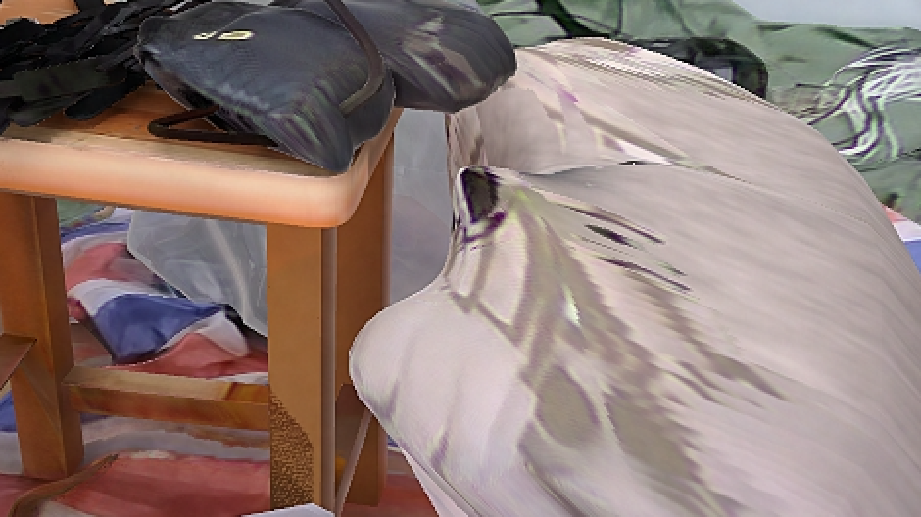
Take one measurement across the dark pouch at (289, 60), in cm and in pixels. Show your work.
Physical size ≈ 20.1 cm
Endpoints: (139, 31), (485, 98)
Apparent size = √((485 - 139)² + (98 - 31)²) = 352 px
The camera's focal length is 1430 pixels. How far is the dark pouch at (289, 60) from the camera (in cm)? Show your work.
Distance from the camera = focal length · physical size / apparent size = 1430 · 20.1 / 352 = 81.7 cm
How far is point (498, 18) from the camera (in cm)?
198.6
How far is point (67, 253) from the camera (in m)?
1.338
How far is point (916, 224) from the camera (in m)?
1.587
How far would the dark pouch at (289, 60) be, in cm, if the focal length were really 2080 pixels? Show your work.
Distance from the camera = focal length · physical size / apparent size = 2080 · 20.1 / 352 = 118.8 cm
